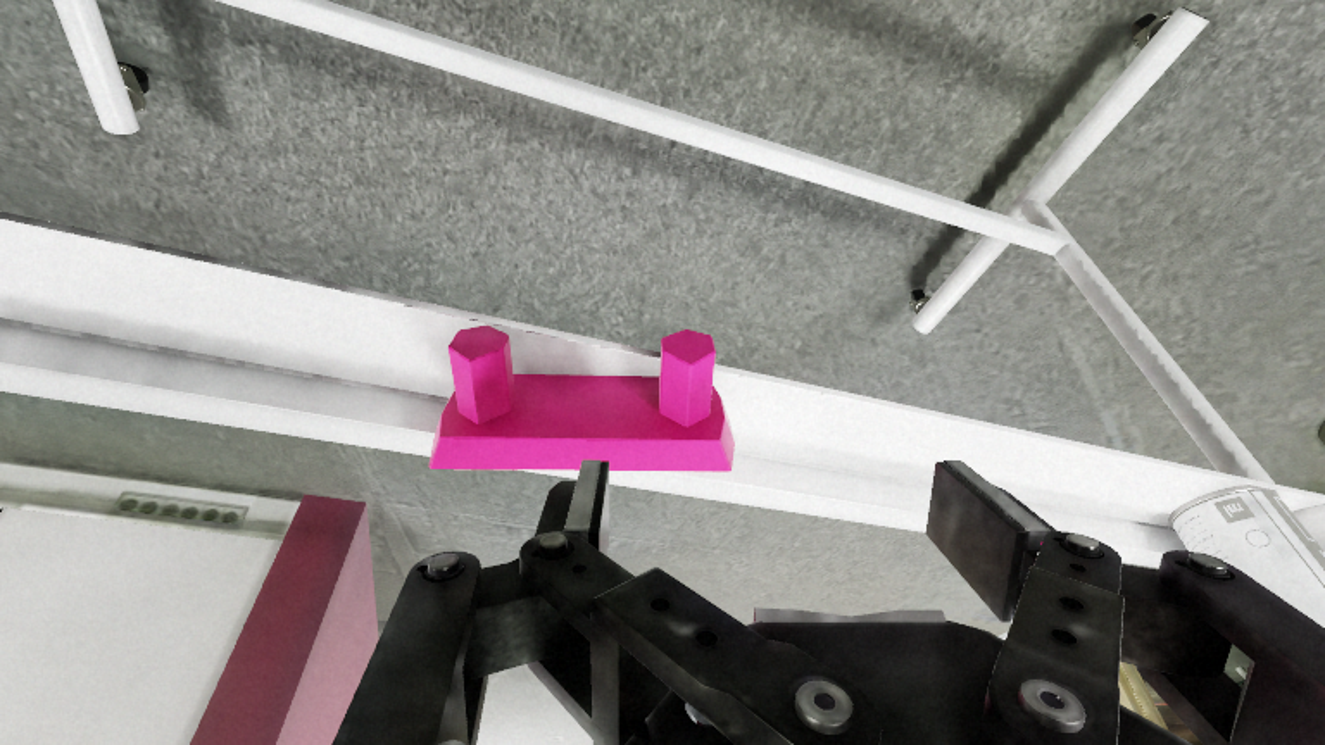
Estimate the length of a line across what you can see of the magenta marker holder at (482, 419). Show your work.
Real size ≈ 13.1 cm
Edge pixels: (450, 396), (722, 402)
Size in pixels = √((722 - 450)² + (402 - 396)²) = 272 px
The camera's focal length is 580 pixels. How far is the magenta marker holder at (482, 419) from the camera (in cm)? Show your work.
Depth = focal length × real size / size in pixels = 580 × 13.1 / 272 = 27.9 cm
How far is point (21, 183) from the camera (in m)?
0.945
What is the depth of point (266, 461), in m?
1.547
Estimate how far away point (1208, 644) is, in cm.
10.3
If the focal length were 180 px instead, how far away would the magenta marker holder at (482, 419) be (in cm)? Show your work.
Depth = focal length × real size / size in pixels = 180 × 13.1 / 272 = 8.7 cm
